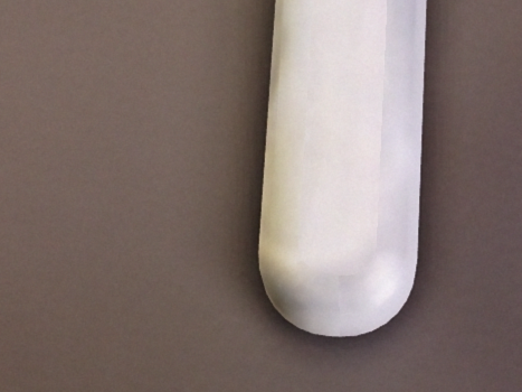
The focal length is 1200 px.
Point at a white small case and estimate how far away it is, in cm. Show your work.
Pixel: (358, 151)
Edges: (268, 112), (422, 118)
Size in the image = sqrt((422 - 268)**2 + (118 - 112)**2) = 154 px
True size ~ 2.3 cm
Depth = focal length * true size / size in the image = 1200 * 2.3 / 154 = 17.9 cm
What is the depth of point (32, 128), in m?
0.189
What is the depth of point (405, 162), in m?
0.172
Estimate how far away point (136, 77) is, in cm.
19.1
